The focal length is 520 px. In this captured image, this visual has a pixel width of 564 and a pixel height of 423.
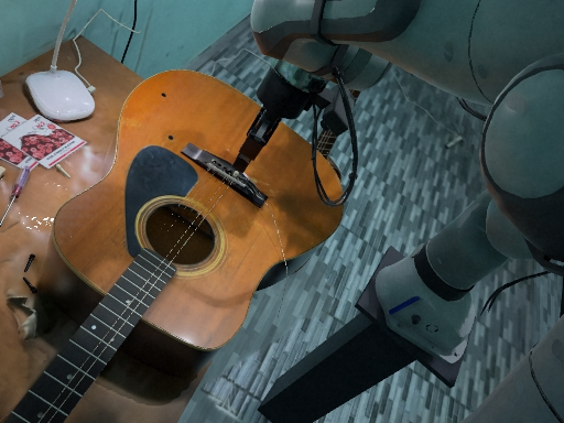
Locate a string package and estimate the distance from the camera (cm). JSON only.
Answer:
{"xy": [47, 144], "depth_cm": 87.5}

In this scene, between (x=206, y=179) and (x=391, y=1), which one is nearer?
(x=391, y=1)

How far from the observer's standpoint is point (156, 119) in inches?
34.06

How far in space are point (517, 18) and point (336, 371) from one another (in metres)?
0.970

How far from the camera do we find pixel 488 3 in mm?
379

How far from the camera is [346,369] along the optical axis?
1.169m

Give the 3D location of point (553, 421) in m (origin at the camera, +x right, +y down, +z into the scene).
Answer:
(0.150, 0.116, 0.289)

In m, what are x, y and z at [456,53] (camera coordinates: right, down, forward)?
(0.135, -0.123, 0.407)

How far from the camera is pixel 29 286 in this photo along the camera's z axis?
722 mm

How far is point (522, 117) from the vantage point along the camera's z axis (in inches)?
10.63

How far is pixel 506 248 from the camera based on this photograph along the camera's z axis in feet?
2.474

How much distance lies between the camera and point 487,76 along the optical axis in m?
0.390

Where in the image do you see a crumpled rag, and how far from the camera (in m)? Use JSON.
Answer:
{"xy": [25, 325], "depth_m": 0.682}

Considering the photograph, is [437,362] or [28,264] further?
[437,362]

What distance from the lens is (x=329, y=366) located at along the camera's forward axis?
1191 mm

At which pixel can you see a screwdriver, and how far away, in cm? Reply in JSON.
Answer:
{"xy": [15, 195], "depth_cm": 78.6}

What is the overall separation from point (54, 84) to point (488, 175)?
2.766 ft

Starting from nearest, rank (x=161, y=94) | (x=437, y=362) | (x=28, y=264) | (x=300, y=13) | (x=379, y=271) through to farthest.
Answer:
(x=300, y=13)
(x=28, y=264)
(x=161, y=94)
(x=437, y=362)
(x=379, y=271)

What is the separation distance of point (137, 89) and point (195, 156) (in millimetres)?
157

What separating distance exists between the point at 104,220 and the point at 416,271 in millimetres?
554
